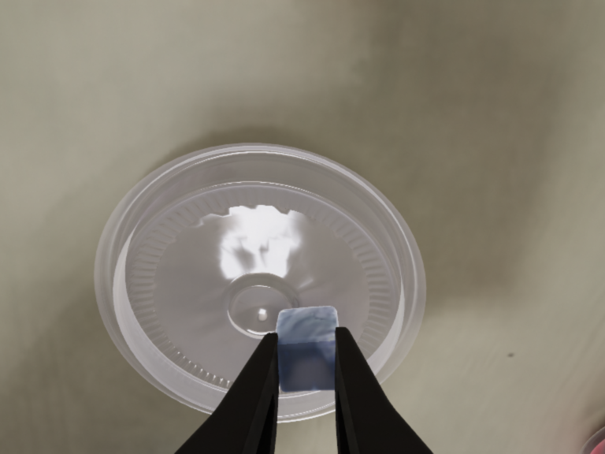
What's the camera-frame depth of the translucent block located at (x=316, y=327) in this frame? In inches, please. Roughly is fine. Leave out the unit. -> 4
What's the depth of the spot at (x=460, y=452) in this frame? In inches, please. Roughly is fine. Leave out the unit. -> 6
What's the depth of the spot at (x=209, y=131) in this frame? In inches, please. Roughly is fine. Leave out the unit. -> 4
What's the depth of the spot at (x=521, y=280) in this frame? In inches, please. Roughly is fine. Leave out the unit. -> 5
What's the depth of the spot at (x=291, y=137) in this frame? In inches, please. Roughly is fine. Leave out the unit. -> 4
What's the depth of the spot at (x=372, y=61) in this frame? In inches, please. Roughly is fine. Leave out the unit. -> 4
